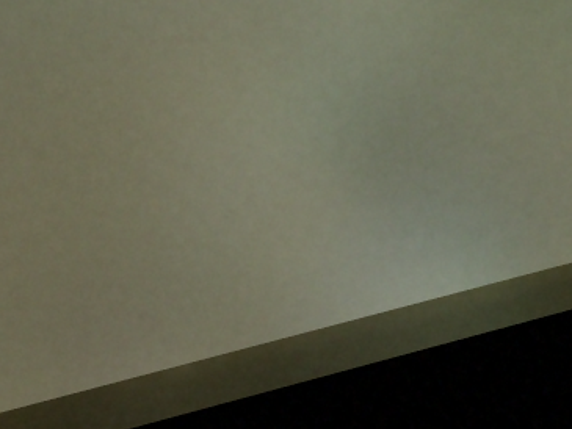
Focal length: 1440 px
More than 9 feet between the camera and pixel (481,354)? (Y/N)
N
So how far away from us is pixel (491,367) in this picture (feet)? Roughly is fine. Write numbers in words.
Five feet
depth of pixel (273,356)
Answer in feet. Roughly is fine. Write numbers in words.
Five feet
Could you estimate how far pixel (475,392) is from the camera (feet)? Roughly is fine. Write numbers in words.
Five feet
Where along the depth axis is pixel (506,420), counting from the camera (feet)? Roughly is fine. Write numbers in words.
Five feet
What is the depth value of pixel (431,349) (feet)? Roughly is fine. Write numbers in words.
Five feet
